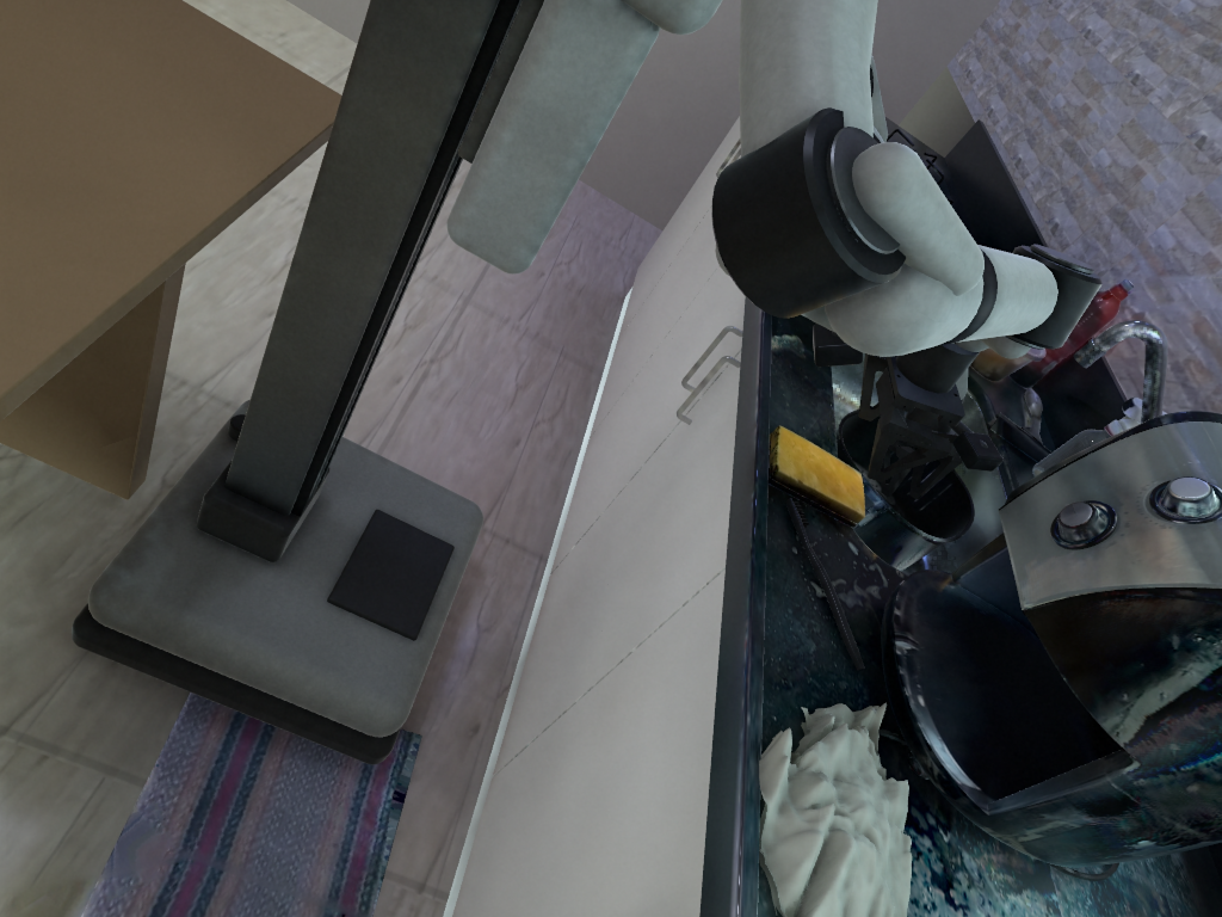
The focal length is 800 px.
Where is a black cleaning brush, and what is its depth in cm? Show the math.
Position in the image: (790, 504)
Edges: (790, 497), (859, 670)
Apparent span = √((859 - 790)² + (670 - 497)²) = 186 px
Real span ≈ 17.9 cm
Distance from the camera = focal length · real span / apparent span = 800 · 17.9 / 186 = 77.0 cm
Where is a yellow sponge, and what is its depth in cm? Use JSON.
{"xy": [831, 491], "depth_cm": 82.1}
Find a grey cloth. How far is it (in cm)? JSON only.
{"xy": [822, 841], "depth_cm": 52.7}
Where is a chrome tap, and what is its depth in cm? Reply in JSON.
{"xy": [1105, 343], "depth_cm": 90.6}
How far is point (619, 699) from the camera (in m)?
0.94
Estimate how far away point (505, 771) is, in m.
1.21
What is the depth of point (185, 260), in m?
0.79
